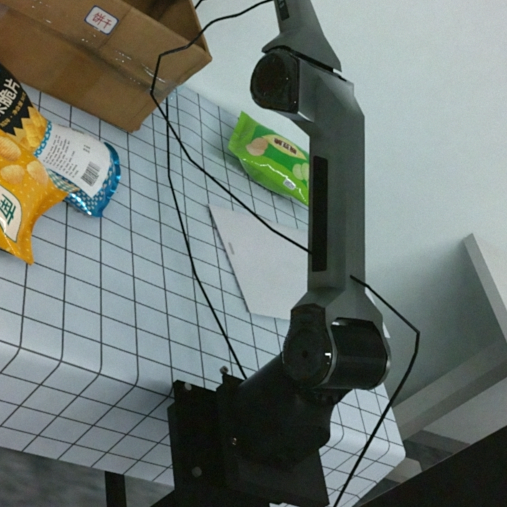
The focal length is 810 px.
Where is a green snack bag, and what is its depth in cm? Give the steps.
Position in the image: (281, 169)
Endpoints: (259, 183), (287, 138)
Apparent size = √((287 - 259)² + (183 - 138)²) = 53 px
Physical size ≈ 9.1 cm
Distance from the camera = focal length · physical size / apparent size = 810 · 9.1 / 53 = 139.1 cm
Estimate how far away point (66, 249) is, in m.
0.95
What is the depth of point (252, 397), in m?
0.79
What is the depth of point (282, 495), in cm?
79.5
